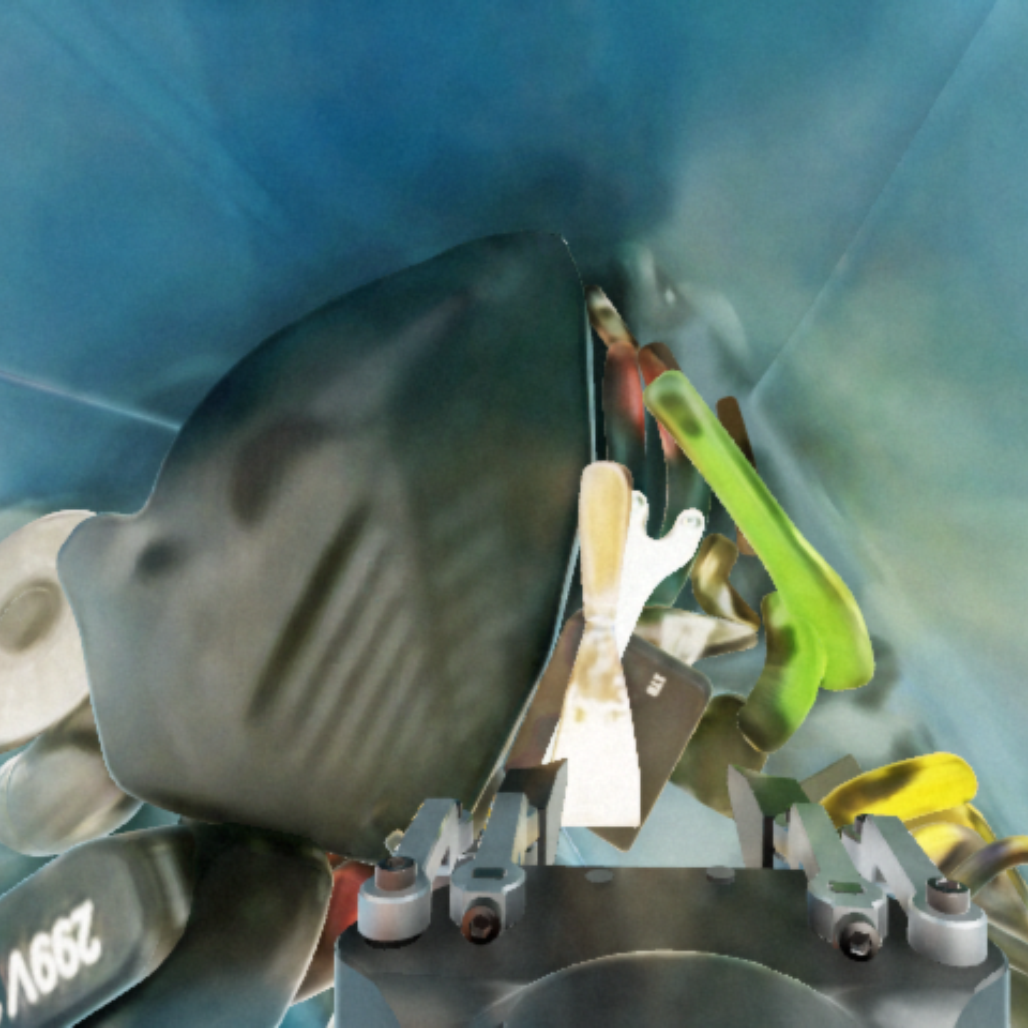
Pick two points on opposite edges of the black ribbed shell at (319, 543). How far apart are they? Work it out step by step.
Physical span ~ 22.5 cm
Opposite edges: (249, 824), (388, 274)
Apparent span = sqrt((388 - 249)**2 + (824 - 274)**2) = 567 px
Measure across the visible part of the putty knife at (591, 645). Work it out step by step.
Physical span ~ 17.4 cm
Opposite edges: (586, 467), (597, 826)
Apparent span = sqrt((597 - 586)**2 + (826 - 467)**2) = 359 px
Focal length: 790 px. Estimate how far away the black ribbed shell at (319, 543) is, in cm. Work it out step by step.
Depth = focal length * physical span / apparent span = 790 * 22.5 / 567 = 31.3 cm
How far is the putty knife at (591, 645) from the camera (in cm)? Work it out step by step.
Depth = focal length * physical span / apparent span = 790 * 17.4 / 359 = 38.3 cm
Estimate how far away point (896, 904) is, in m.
0.12
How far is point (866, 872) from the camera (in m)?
0.14
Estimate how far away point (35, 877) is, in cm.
28.7
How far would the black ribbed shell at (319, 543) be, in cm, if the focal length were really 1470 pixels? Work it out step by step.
Depth = focal length * physical span / apparent span = 1470 * 22.5 / 567 = 58.3 cm
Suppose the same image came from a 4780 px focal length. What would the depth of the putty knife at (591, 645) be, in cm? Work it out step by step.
Depth = focal length * physical span / apparent span = 4780 * 17.4 / 359 = 231.7 cm
